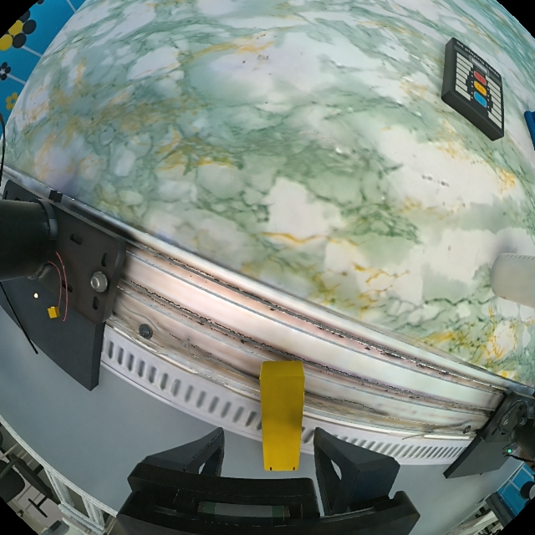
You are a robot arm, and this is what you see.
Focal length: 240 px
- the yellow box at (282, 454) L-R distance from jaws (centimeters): right by 1.2
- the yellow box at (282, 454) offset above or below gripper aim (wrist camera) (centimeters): down by 3.1
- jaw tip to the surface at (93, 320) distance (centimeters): 15.3
